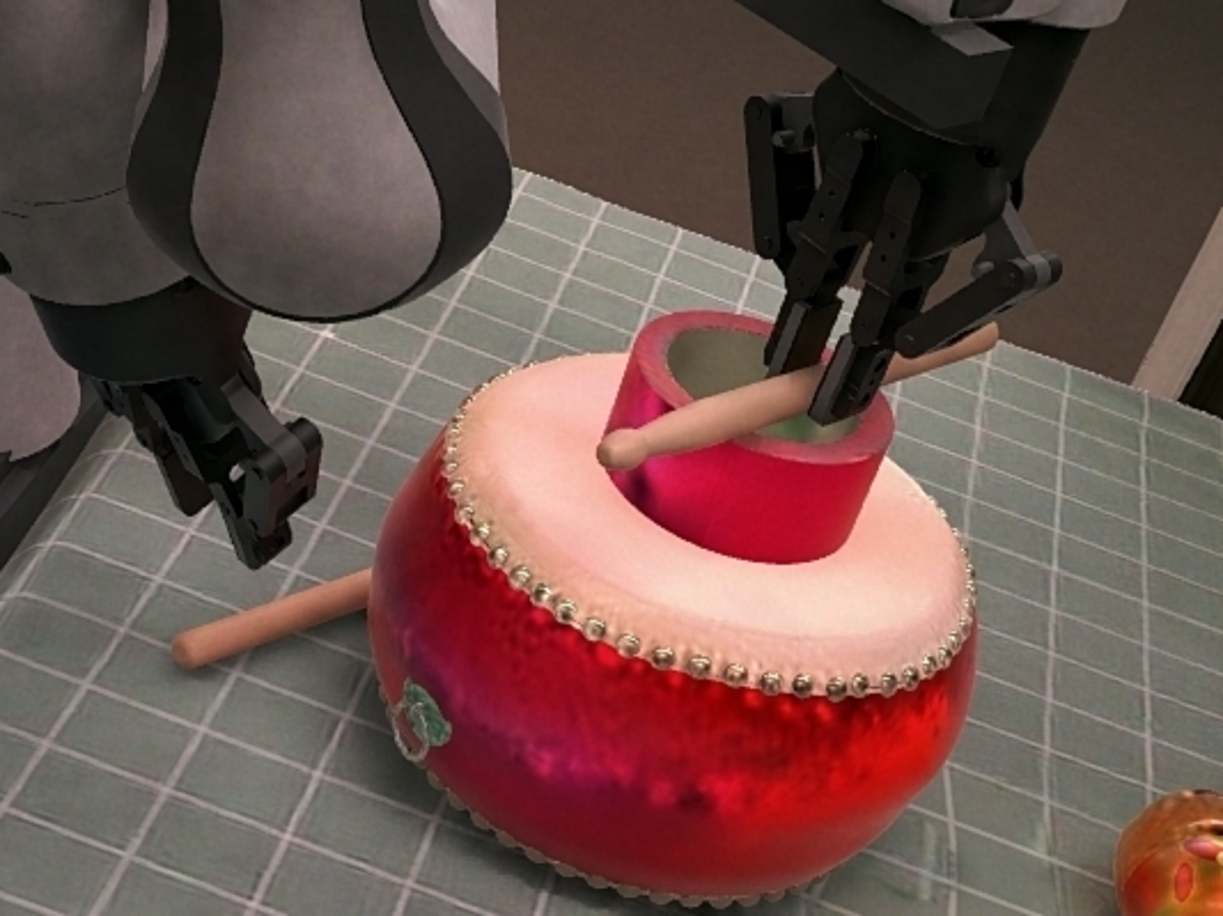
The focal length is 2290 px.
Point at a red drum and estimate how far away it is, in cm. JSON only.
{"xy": [515, 542], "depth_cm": 82.5}
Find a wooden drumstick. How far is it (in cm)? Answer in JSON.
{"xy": [239, 630], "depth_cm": 91.5}
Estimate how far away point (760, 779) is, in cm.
81.2
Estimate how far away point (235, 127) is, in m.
0.561
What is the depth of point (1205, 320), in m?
1.622
